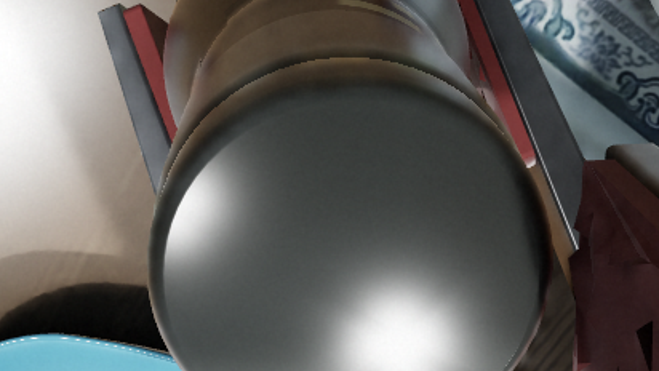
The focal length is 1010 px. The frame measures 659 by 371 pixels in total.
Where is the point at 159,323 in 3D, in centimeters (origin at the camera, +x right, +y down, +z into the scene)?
(-1.3, 1.0, 7.6)

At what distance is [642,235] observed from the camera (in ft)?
0.202

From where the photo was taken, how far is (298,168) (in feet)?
0.233

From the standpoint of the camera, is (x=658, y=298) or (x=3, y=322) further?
(x=3, y=322)

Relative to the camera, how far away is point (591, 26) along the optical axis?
0.261 metres

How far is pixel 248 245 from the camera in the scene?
7.3cm

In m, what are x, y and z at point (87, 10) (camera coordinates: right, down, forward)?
(-0.062, -0.045, 0.259)

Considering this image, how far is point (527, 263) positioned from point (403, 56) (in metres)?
0.018

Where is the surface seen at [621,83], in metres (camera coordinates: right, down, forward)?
(0.076, -0.026, 0.267)

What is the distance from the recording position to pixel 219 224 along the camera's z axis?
0.236 feet

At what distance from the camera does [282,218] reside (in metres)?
0.072

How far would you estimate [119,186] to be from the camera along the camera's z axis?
274 mm

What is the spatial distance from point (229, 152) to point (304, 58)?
1.2 cm

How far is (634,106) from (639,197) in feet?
0.699

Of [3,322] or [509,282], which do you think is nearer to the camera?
[509,282]

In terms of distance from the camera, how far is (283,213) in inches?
2.83

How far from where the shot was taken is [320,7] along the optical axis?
99mm

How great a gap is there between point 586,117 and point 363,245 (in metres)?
0.193

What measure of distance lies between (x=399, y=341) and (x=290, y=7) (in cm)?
4.1

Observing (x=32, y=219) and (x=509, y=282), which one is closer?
(x=509, y=282)
